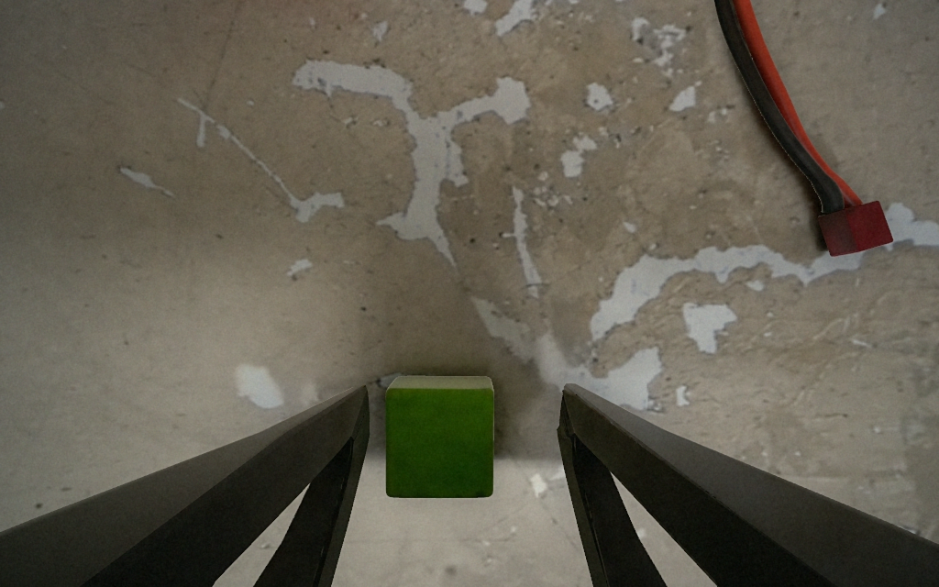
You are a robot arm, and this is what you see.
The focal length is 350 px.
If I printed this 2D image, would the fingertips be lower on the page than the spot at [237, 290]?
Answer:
yes
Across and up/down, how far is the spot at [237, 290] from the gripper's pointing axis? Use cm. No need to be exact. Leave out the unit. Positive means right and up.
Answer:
(-7, 3)
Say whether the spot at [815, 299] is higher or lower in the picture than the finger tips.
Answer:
higher
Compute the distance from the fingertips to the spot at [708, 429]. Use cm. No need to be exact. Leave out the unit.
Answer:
8
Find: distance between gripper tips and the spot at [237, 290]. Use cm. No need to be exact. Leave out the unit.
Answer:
8
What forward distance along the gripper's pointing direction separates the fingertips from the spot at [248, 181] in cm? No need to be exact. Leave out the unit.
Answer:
3
